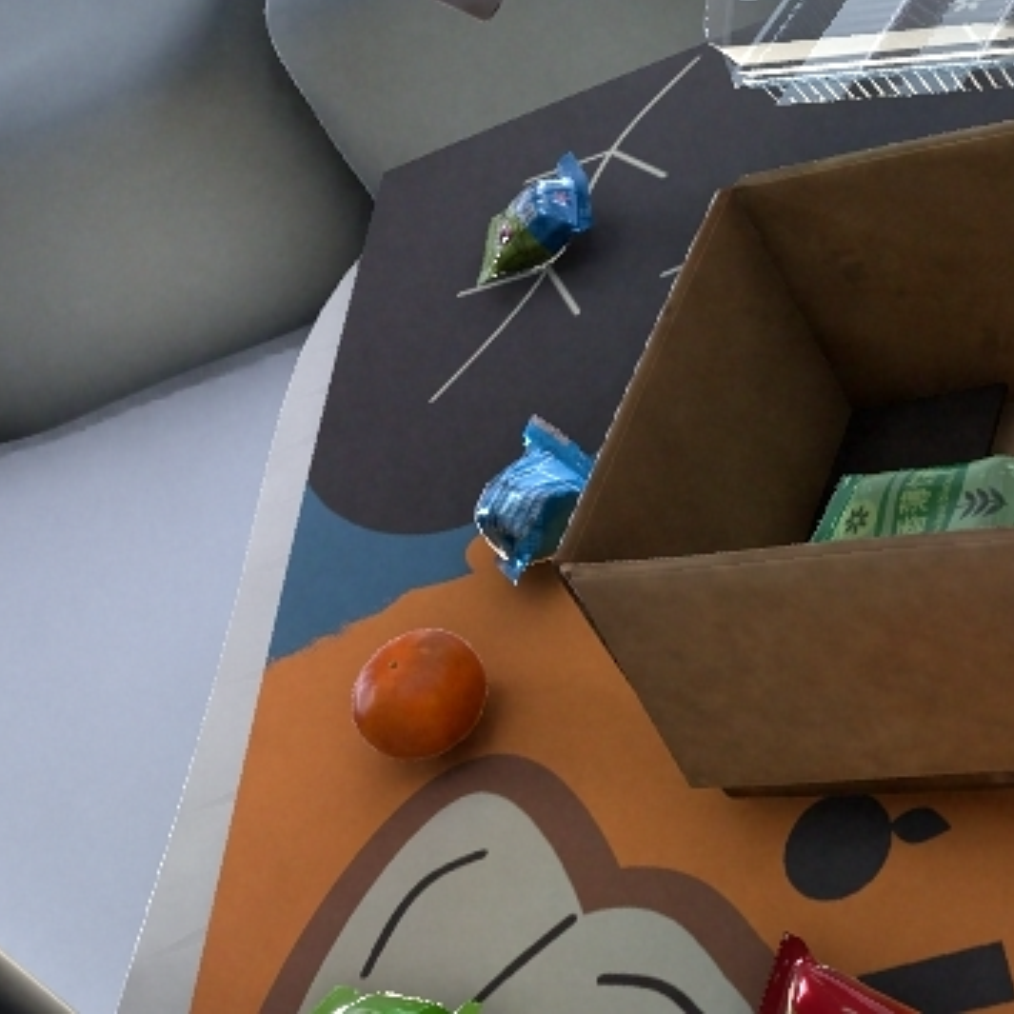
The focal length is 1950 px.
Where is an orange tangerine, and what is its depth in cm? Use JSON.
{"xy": [429, 686], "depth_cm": 57.4}
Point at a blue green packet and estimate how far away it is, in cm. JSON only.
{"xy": [566, 212], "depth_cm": 75.2}
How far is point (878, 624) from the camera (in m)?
0.446
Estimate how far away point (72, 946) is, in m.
1.723
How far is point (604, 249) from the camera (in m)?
0.762
